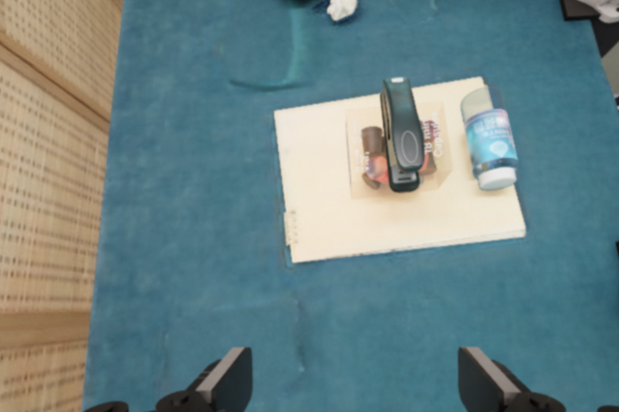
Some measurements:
What left-right and up-down translation of the end effector aligns it with the clear plastic bottle located at (491, 118), leaving depth alone?
[1] 16.6 centimeters to the right, then 17.8 centimeters down
[2] 16.6 centimeters to the right, then 17.8 centimeters up
[3] 16.6 centimeters to the left, then 17.8 centimeters up
[4] 16.6 centimeters to the left, then 17.8 centimeters down
Answer: 2
Along the viewing direction, how far away is the clear plastic bottle located at (491, 118)?
[1] 323.5 centimeters
[2] 79.6 centimeters
[3] 160.5 centimeters
[4] 39.5 centimeters
Answer: 4
What is the remaining forward travel for the fingers to reach the clear box located at (365, 127)?
[1] 24.4 centimeters
[2] 48.3 centimeters
Answer: 1
